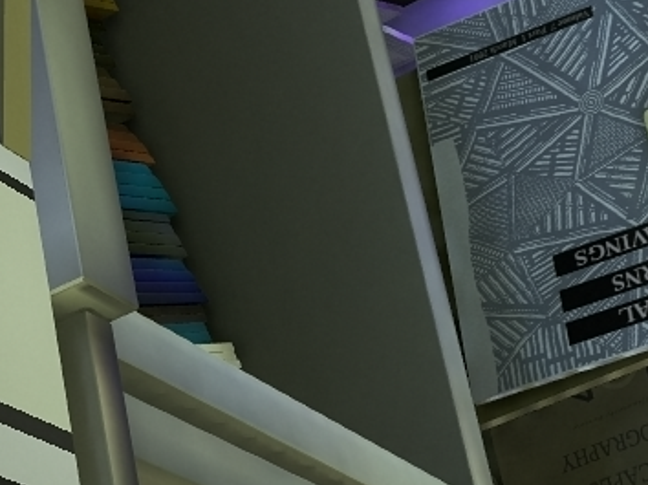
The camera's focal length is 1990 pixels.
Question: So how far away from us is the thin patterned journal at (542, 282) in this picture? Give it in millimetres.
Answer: 1125

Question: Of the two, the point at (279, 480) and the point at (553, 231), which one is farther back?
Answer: point at (553, 231)

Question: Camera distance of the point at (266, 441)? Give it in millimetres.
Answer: 594

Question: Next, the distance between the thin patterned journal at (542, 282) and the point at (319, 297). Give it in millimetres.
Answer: 223

